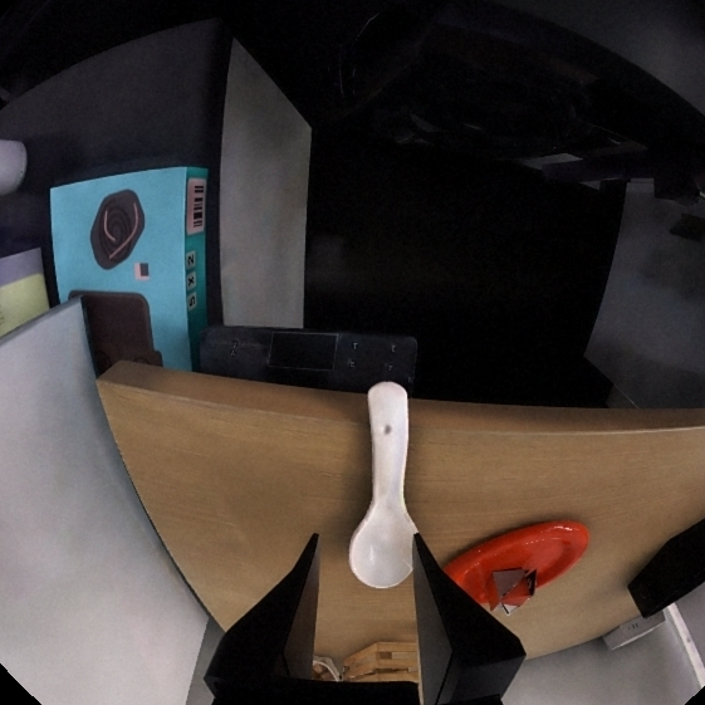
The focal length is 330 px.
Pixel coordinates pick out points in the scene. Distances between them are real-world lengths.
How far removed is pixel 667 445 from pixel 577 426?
10.4cm

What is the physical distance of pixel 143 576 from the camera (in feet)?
1.076

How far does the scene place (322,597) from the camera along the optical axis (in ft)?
0.823

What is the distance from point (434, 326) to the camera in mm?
873

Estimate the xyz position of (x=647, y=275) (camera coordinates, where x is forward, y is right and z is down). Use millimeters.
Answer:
(579, 724, -182)

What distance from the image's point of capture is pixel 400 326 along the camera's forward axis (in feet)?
2.882

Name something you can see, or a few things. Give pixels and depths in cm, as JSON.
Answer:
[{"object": "white spoon", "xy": [371, 559], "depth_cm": 18.7}, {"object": "black box", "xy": [671, 561], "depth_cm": 21.4}, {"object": "white cup", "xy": [16, 187], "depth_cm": 21.6}]

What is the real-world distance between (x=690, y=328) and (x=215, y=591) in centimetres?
91.5

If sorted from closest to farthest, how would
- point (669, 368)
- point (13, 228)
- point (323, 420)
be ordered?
1. point (323, 420)
2. point (13, 228)
3. point (669, 368)

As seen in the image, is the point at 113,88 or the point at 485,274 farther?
the point at 485,274

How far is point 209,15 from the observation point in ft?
1.661

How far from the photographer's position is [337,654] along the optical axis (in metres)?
0.366

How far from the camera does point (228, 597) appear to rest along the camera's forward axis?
27.4 centimetres

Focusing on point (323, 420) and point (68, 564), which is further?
point (68, 564)

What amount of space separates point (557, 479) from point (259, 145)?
448 millimetres

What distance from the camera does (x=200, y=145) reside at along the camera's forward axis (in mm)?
218

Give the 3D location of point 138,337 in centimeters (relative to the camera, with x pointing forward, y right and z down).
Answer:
(25.2, -18.7, -1.2)

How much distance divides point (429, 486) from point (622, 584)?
1.466 ft
